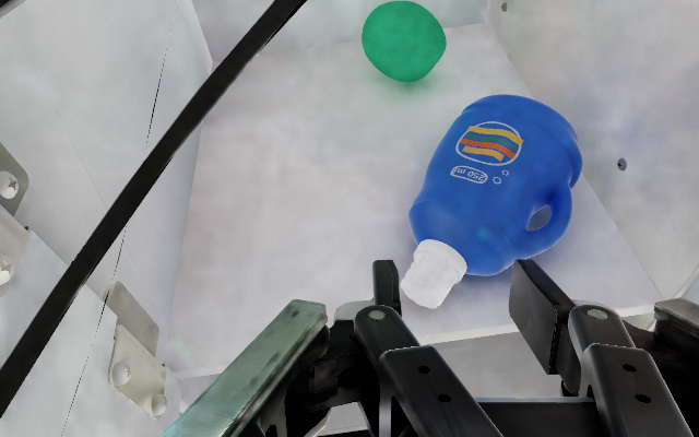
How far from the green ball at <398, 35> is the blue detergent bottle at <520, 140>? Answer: 123 mm
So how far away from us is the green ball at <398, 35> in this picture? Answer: 308 mm
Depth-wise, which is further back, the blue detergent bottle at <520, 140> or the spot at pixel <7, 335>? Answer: The blue detergent bottle at <520, 140>
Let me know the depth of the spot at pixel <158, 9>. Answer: 288 mm
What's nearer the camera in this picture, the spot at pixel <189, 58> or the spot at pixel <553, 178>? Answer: The spot at pixel <553, 178>
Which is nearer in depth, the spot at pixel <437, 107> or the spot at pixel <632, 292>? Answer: The spot at pixel <632, 292>
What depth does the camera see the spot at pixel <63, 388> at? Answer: 138 mm
